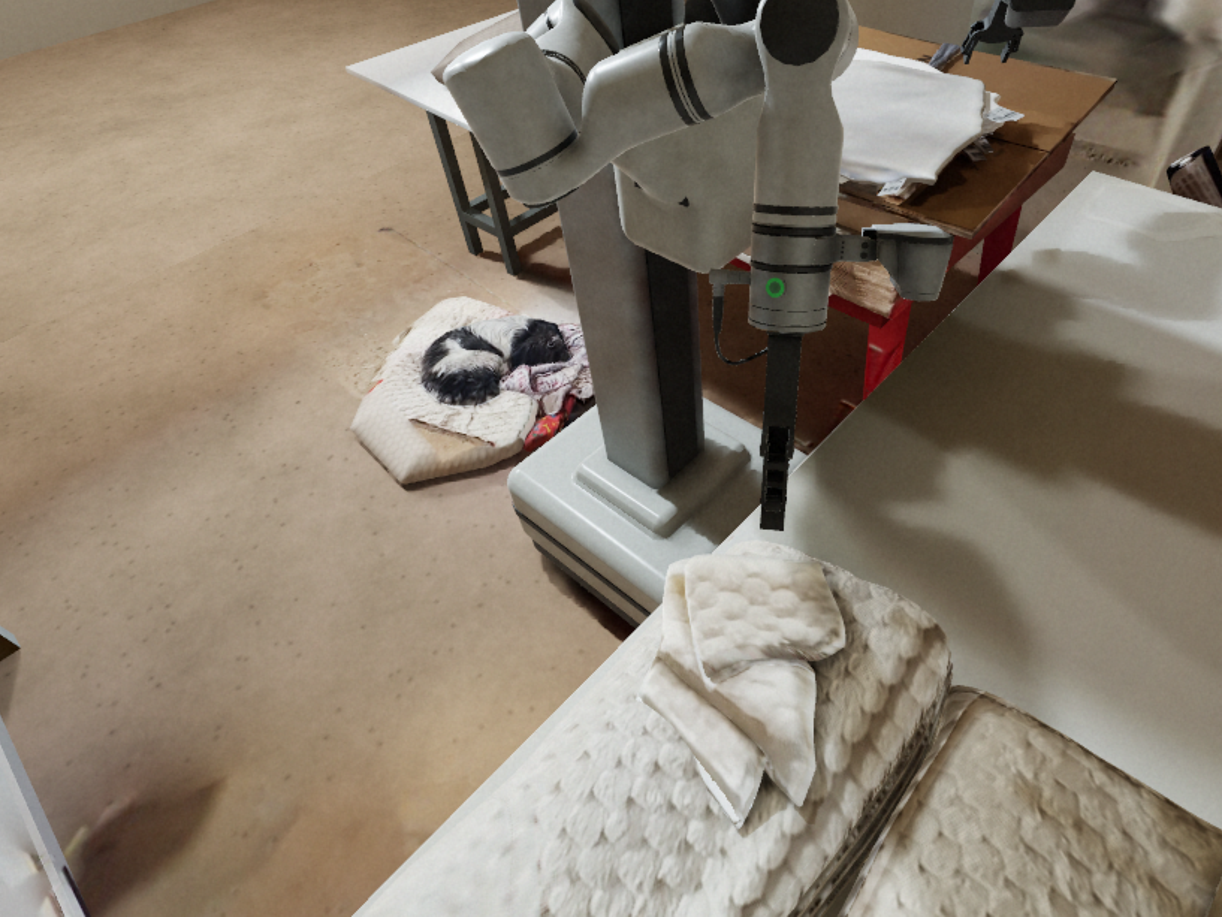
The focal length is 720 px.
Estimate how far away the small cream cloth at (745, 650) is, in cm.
54.6
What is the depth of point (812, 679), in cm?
53.7
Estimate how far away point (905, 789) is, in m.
0.541
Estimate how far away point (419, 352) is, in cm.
224.0
